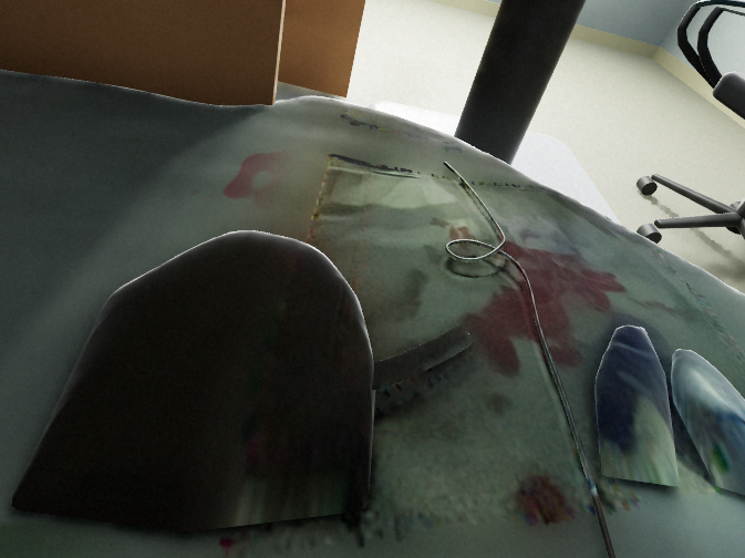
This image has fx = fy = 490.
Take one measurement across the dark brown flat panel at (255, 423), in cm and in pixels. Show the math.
Real size ≈ 17.5 cm
Edges: (87, 339), (369, 480)
Apparent size = √((369 − 87)² + (480 − 339)²) = 315 px
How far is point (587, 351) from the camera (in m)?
0.391
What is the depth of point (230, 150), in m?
0.482
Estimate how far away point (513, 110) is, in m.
0.868
